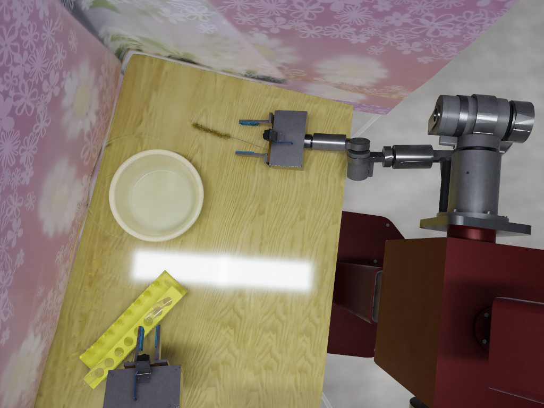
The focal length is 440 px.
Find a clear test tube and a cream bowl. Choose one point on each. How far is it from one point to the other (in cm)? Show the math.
Clear test tube: at (97, 368), depth ≈ 94.0 cm
Cream bowl: at (141, 186), depth ≈ 116.1 cm
Gap across the image ≈ 39.5 cm
Depth gap = 116.1 - 94.0 = 22.1 cm
Total distance = √(gap across the image² + depth gap²) = √(39.5² + 22.1²) = 45.3 cm
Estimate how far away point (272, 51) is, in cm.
101.5
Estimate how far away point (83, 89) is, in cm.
98.4
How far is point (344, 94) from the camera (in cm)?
126.6
